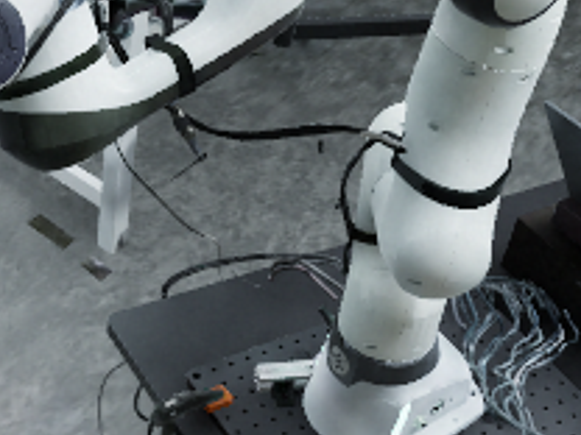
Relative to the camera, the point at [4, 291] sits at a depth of 2.79 metres.
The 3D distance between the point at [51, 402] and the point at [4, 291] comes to 0.36 metres.
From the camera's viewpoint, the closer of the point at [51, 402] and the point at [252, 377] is the point at [252, 377].
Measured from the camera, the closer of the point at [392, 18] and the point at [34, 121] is the point at [34, 121].
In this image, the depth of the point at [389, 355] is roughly 1.39 metres.
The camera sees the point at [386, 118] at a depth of 1.36 metres.
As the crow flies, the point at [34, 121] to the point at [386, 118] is 0.54 metres.
